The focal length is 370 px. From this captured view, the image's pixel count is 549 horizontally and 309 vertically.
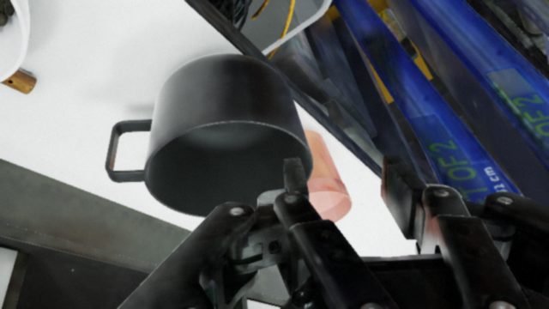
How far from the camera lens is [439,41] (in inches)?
31.76

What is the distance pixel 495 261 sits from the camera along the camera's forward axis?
86 millimetres

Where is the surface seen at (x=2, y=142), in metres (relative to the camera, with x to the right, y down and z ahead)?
(-0.250, -0.011, 0.338)

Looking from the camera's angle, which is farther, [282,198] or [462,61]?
[462,61]

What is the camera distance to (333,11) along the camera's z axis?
127.1 cm

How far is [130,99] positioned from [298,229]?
264 millimetres

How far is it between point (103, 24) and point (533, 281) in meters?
0.283

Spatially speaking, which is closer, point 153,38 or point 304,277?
point 304,277

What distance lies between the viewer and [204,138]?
360 millimetres

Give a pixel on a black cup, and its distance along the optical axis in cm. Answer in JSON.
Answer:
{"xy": [240, 149], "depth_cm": 36.7}

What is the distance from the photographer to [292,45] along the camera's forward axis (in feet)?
2.084

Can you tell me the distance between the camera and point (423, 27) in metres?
0.895

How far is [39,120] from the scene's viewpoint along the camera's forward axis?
1.060ft

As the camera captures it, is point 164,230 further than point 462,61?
No

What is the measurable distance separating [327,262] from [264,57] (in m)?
0.273

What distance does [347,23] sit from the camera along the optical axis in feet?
3.333

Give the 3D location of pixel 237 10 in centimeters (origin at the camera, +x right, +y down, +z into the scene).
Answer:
(-5.9, -22.8, 58.5)

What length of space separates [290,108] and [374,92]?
83.9 centimetres
